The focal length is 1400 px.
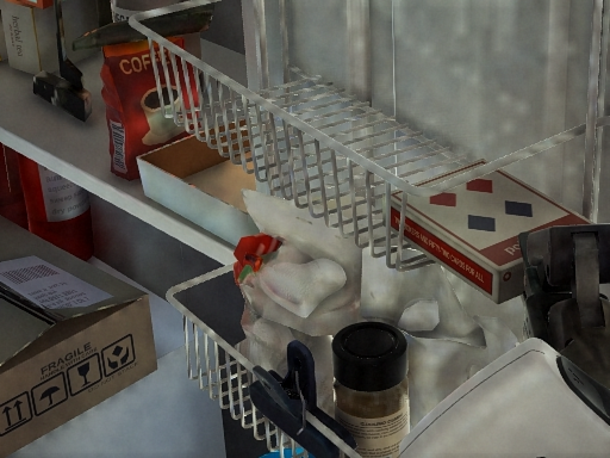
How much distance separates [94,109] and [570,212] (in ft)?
2.944

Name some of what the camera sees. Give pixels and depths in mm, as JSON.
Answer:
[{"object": "white door", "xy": [523, 76], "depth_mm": 745}, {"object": "black bag clip", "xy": [266, 396], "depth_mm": 833}]

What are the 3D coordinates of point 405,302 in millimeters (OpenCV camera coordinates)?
(60, 43, 825)

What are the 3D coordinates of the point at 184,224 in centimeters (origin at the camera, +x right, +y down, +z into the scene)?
(-10.8, -0.4, 124.5)

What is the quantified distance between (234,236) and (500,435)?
759 mm

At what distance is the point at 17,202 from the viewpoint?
2.028 meters

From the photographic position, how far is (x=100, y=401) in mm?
1744

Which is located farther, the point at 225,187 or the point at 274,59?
the point at 225,187

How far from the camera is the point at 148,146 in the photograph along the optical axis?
131.6 cm

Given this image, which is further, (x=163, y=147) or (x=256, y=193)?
(x=163, y=147)

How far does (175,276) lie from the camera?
191.4cm

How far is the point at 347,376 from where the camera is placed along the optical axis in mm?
791

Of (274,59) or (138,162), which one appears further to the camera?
(138,162)

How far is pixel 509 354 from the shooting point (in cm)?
45.5

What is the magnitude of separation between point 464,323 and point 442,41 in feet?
0.535

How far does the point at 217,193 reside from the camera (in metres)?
1.286

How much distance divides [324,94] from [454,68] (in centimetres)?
11.6

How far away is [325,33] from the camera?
2.929 ft
